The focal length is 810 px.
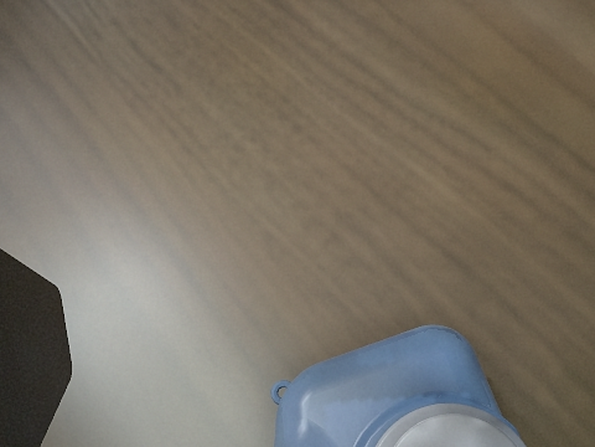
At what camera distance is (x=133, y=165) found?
0.765 ft

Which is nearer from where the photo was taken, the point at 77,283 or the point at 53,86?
the point at 77,283

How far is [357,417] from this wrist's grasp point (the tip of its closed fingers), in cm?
9.5

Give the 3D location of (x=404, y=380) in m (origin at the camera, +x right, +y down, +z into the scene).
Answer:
(0.024, 0.035, 0.181)

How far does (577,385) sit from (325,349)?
64 millimetres

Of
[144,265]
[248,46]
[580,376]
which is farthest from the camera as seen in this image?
[248,46]

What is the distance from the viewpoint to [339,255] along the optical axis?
21.8cm

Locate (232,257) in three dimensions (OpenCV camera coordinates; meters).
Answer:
(-0.018, 0.009, 0.220)

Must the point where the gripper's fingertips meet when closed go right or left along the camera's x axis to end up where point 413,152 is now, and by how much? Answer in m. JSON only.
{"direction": "right", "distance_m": 0.027}

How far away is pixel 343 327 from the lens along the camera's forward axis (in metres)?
0.21

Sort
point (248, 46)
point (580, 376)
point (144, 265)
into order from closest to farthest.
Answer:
point (580, 376)
point (144, 265)
point (248, 46)

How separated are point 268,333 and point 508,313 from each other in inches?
2.47

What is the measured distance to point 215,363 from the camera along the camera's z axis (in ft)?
0.69

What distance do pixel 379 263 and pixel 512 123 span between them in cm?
5.7

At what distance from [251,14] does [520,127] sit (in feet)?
0.29

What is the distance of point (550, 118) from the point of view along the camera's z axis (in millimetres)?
228

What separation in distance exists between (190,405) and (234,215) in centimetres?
5.3

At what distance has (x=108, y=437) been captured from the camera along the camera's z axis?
205 mm

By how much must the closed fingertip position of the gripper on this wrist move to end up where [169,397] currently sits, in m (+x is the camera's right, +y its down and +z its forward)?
(-0.038, 0.033, 0.117)

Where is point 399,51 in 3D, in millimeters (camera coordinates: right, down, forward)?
(31, -51, 240)

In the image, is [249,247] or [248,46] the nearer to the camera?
[249,247]

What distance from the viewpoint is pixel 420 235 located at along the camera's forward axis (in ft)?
0.72

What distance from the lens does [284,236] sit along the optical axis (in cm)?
22.1

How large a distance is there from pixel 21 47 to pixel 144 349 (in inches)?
4.14

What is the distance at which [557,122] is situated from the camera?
0.23m

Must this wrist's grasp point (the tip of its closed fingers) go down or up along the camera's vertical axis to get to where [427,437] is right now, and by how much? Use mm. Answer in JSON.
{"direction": "down", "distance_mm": 29}

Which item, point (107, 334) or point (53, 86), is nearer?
point (107, 334)
